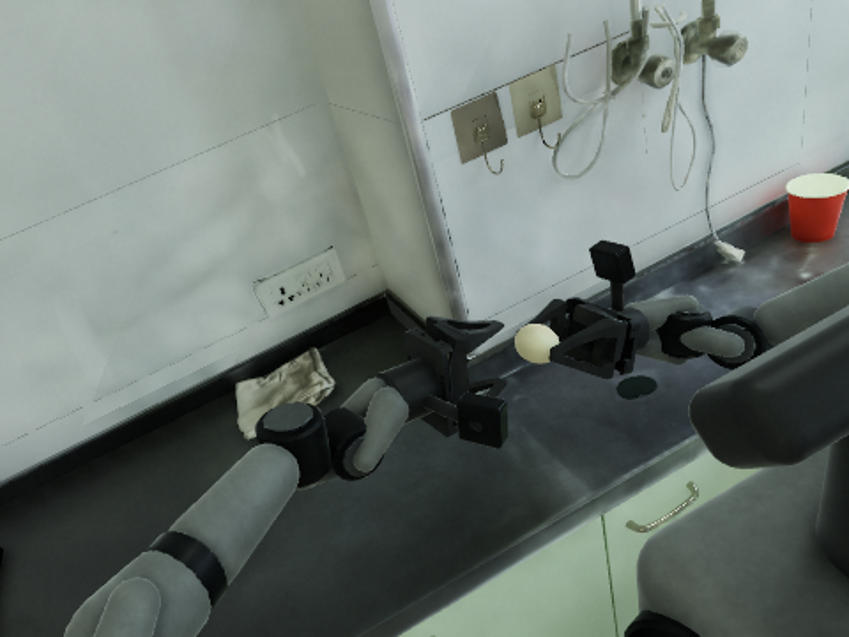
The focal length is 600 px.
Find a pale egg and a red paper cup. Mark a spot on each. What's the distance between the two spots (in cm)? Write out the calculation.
Pale egg: at (538, 340), depth ~ 65.8 cm
Red paper cup: at (810, 206), depth ~ 89.2 cm
Gap in the image plane ~ 51.4 cm
Depth gap = 89.2 - 65.8 = 23.4 cm
Straight-line distance = sqrt(gap in the image plane**2 + depth gap**2) = sqrt(51.4**2 + 23.4**2) = 56.5 cm
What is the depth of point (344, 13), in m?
0.723
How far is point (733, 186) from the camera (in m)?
0.921
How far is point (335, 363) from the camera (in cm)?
105.2
